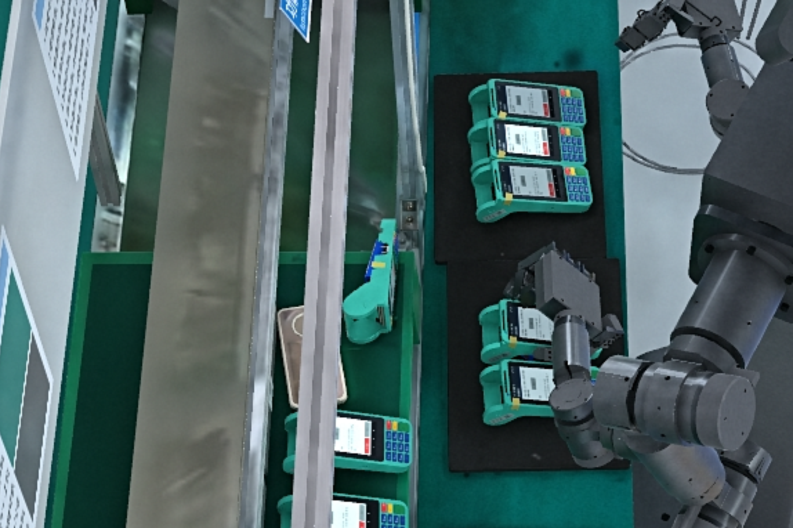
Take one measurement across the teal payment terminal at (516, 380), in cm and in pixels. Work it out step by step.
Physical size ≈ 8.1 cm
Edges: (515, 359), (520, 415)
Apparent size = sqrt((520 - 515)^2 + (415 - 359)^2) = 56 px
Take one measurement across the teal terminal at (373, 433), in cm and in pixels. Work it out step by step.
Physical size ≈ 7.9 cm
Edges: (370, 469), (376, 414)
Apparent size = sqrt((376 - 370)^2 + (469 - 414)^2) = 55 px
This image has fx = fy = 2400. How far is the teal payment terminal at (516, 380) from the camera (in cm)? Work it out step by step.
Depth = focal length * physical size / apparent size = 2400 * 8.1 / 56 = 347.1 cm
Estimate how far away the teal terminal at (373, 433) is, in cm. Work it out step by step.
Depth = focal length * physical size / apparent size = 2400 * 7.9 / 55 = 344.7 cm
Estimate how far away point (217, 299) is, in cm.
329.7
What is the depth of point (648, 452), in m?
2.800
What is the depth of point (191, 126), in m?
3.459
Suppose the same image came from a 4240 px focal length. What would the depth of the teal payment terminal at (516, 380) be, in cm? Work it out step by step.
Depth = focal length * physical size / apparent size = 4240 * 8.1 / 56 = 613.3 cm
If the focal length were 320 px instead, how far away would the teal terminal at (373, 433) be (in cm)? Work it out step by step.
Depth = focal length * physical size / apparent size = 320 * 7.9 / 55 = 46.0 cm
